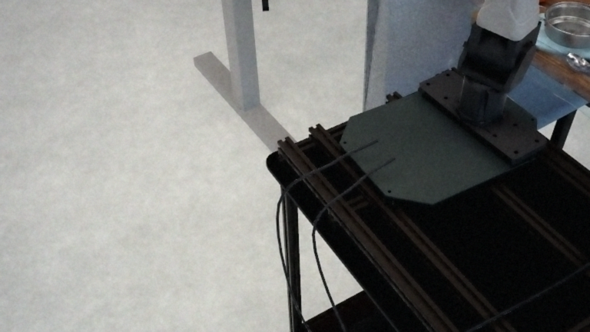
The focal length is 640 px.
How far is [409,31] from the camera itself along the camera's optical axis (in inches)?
47.12

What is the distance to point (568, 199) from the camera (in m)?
0.90

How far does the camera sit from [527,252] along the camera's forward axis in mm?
841

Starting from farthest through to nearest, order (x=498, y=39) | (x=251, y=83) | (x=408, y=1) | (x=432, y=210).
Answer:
(x=251, y=83)
(x=408, y=1)
(x=432, y=210)
(x=498, y=39)

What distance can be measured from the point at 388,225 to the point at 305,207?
12.0cm

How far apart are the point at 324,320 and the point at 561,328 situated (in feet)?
2.09

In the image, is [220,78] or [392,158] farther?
[220,78]

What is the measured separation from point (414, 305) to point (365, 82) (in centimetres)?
65.4

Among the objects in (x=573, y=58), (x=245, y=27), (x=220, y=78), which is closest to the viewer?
(x=573, y=58)

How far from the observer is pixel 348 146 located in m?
0.90

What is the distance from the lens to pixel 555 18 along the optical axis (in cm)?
106.5

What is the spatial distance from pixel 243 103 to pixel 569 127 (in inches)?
37.34

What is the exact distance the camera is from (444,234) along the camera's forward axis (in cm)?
86.6

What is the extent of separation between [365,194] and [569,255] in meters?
0.27

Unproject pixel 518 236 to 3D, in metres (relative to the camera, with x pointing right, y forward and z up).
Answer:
(0.301, 0.861, -0.095)

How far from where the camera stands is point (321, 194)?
0.87 m

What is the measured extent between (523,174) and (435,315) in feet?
1.02

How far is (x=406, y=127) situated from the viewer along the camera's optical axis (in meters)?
0.93

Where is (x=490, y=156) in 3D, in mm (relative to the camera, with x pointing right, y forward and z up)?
(272, 886, 13)

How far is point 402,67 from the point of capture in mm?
1246

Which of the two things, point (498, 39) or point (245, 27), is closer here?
point (498, 39)

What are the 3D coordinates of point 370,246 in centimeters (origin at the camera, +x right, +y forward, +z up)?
(9.6, 80.6, -10.2)

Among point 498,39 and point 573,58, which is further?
point 573,58
